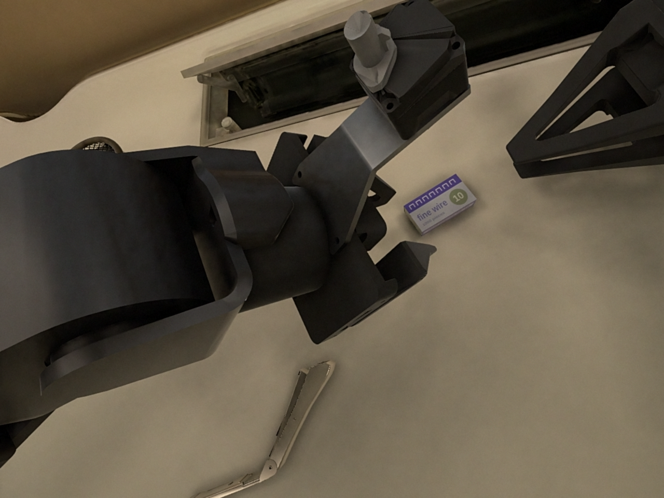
Which would the camera see as farther away: the cable tray at (212, 64) or the spot at pixel (332, 294)?
The cable tray at (212, 64).
What is the depth value of the spot at pixel (107, 302)?
0.068 m.
Work out how far the silver stapler at (309, 383) is from the camera's viewpoint.
0.226 m.
Kindly provide the distance between the spot at pixel (107, 302) and the cable tray at (212, 64).
0.312 m.
If you measured straight from the silver stapler at (309, 383) to the spot at pixel (567, 171) with a ruler, what would you get?
0.245 m.
